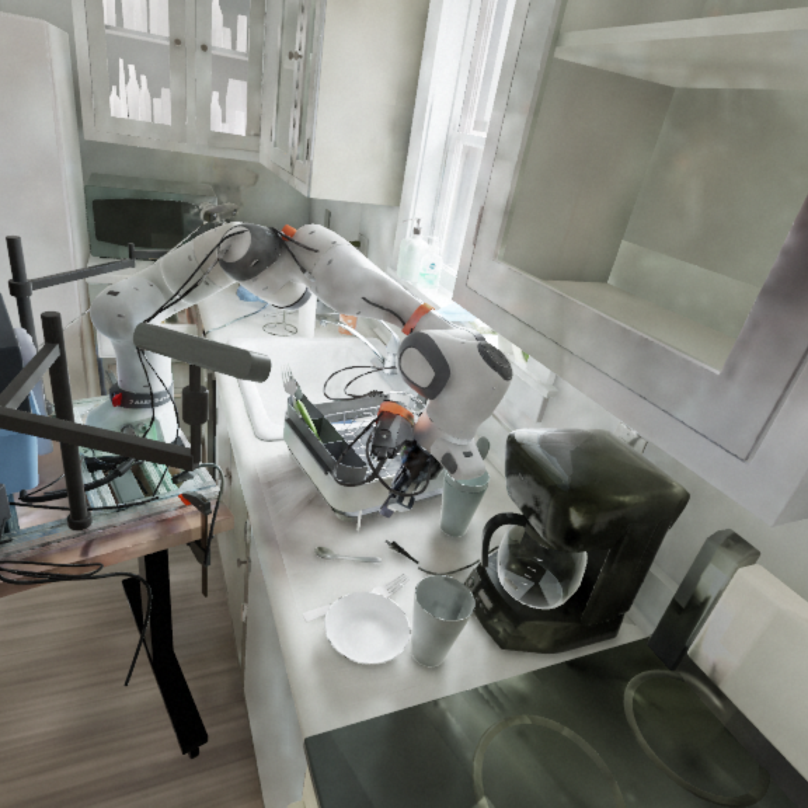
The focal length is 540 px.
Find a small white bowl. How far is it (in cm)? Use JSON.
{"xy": [378, 623], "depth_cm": 89.7}
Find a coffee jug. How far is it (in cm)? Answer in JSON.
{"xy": [561, 571], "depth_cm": 85.6}
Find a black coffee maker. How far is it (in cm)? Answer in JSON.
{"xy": [585, 486], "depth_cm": 76.9}
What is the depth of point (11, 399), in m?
0.711
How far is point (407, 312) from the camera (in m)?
0.963
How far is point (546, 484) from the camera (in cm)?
77.5
